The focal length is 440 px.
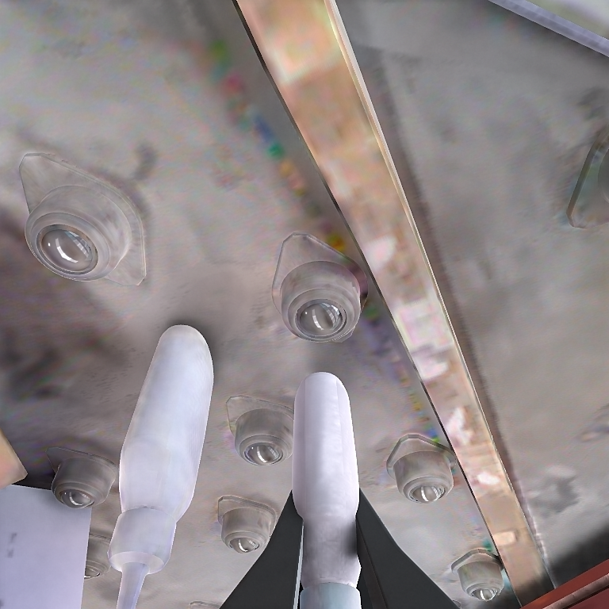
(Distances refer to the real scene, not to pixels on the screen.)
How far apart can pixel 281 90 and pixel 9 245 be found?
100 mm

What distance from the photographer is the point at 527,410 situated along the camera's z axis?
0.186m

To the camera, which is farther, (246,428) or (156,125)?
(246,428)

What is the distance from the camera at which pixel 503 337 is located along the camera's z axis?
0.526ft

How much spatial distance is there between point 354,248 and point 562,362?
9.7cm

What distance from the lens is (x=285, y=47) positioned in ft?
0.295

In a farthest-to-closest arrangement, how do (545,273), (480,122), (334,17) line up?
(545,273) > (480,122) > (334,17)

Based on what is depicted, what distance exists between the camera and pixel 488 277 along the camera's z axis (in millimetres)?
144

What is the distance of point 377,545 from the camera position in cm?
10.0

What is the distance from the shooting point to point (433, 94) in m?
0.110

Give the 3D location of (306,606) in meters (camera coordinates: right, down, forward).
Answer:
(0.000, 0.073, 0.106)

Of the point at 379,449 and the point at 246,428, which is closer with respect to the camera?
the point at 246,428

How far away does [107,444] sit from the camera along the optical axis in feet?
0.657

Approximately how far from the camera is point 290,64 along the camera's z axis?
92 millimetres

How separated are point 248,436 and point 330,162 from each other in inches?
4.55

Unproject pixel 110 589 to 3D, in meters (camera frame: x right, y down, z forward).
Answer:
(-0.134, 0.197, 0.305)

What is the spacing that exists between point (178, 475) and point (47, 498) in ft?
0.429
